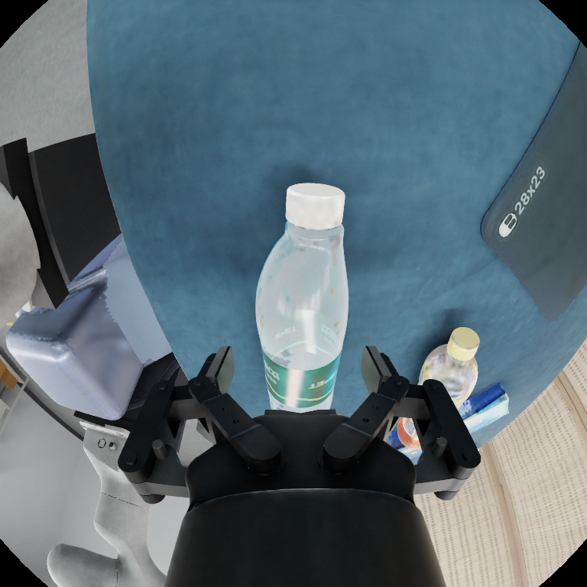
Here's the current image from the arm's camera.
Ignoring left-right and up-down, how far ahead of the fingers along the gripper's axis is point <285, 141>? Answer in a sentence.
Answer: In the gripper's forward direction, the gap from the tips to point <285, 141> measures 1.0cm.
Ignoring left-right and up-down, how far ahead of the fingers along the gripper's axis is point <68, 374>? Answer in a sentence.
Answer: In the gripper's forward direction, the gap from the tips to point <68, 374> measures 6.7cm.
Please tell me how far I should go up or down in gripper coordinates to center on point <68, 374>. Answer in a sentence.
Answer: In the gripper's frame, the vertical correction needed to align with point <68, 374> is 9.9cm down.
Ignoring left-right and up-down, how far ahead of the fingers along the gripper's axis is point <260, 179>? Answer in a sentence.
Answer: In the gripper's forward direction, the gap from the tips to point <260, 179> measures 1.8cm.
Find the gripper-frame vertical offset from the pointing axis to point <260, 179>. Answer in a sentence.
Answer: The up/down offset of point <260, 179> from the tool axis, in the tool frame, is 11.3cm up.
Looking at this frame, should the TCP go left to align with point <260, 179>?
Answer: yes
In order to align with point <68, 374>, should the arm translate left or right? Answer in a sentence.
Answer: With respect to the fingers, point <68, 374> is located on the left.
